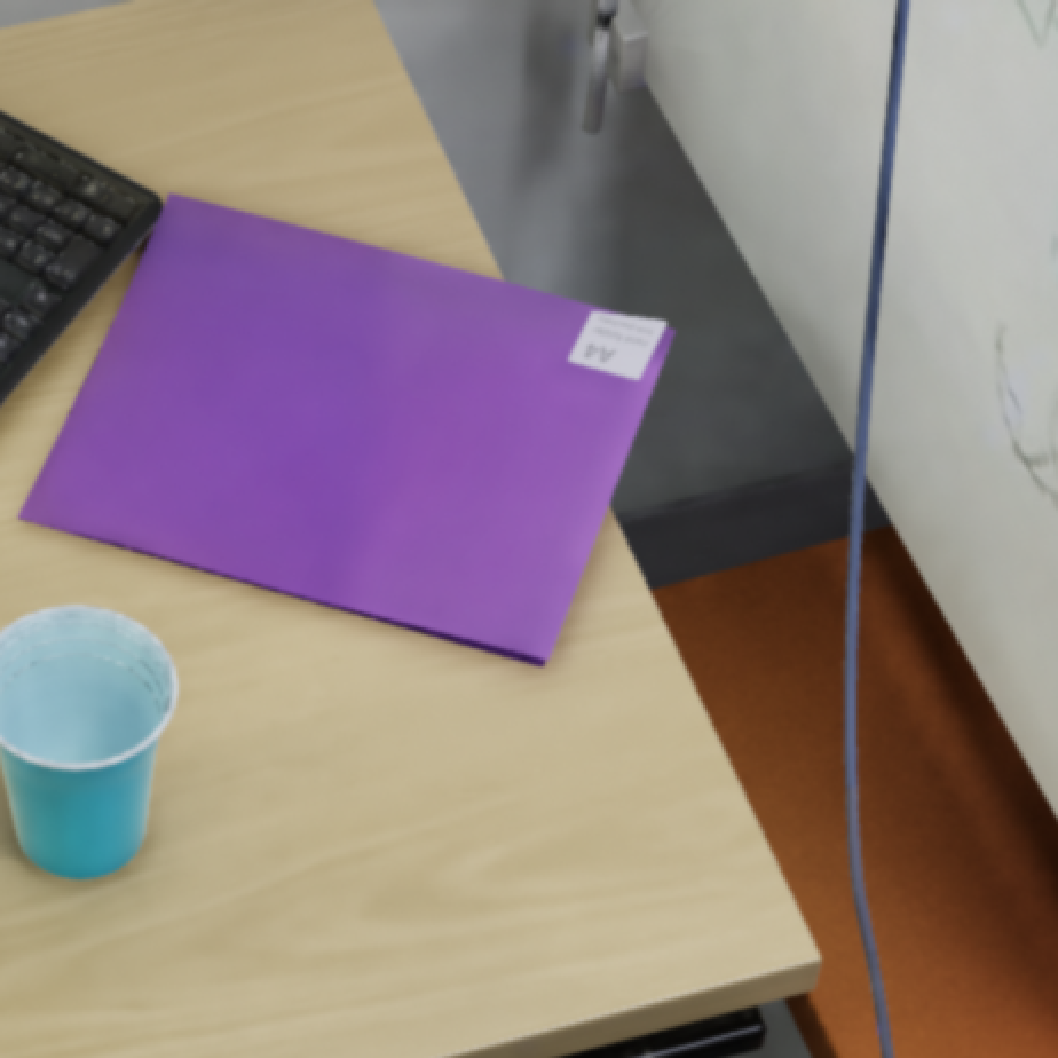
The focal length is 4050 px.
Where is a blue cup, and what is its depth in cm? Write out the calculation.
Position in the image: (99, 669)
Edge pixels: (49, 609), (130, 858)
Span in pixels = √((130 - 49)² + (858 - 609)²) = 262 px
True span ≈ 13.3 cm
Distance = focal length × true span / span in pixels = 4050 × 13.3 / 262 = 205.6 cm
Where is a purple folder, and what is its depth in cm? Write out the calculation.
Position in the image: (202, 424)
Edge pixels: (98, 351), (611, 496)
Span in pixels = √((611 - 98)² + (496 - 351)²) = 533 px
True span ≈ 28.7 cm
Distance = focal length × true span / span in pixels = 4050 × 28.7 / 533 = 218.1 cm
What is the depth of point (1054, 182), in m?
1.92
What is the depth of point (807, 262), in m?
2.25
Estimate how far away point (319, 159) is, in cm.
225.7
